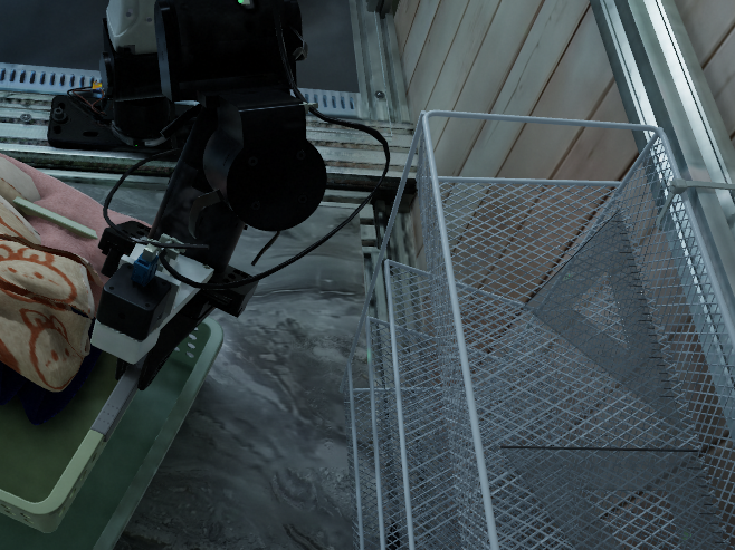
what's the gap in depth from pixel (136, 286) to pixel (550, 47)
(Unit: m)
by 0.212 m
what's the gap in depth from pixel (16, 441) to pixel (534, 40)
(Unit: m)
by 0.100 m
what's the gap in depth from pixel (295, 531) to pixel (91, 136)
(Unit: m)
by 0.185 m
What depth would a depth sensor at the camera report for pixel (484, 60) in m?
Somewhere near 0.799 m.
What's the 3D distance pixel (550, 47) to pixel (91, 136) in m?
Approximately 0.496 m.
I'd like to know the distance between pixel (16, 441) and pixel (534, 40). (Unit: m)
Best guess: 0.519 m.
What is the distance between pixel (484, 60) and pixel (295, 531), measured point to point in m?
Best guess: 0.470 m.
